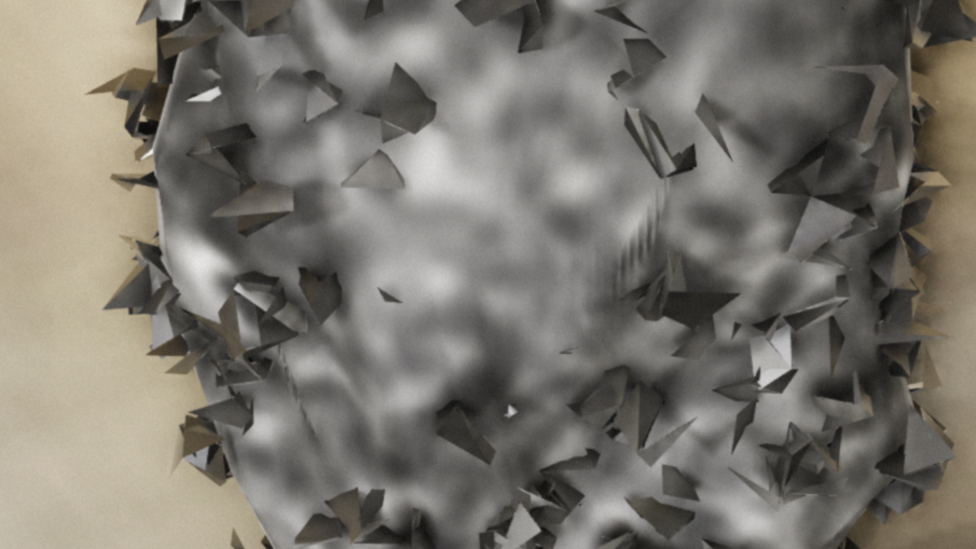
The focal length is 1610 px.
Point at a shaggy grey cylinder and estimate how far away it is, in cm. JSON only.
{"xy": [675, 268], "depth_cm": 10.3}
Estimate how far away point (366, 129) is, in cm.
10.2
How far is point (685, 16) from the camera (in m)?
0.097
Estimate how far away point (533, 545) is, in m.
0.122
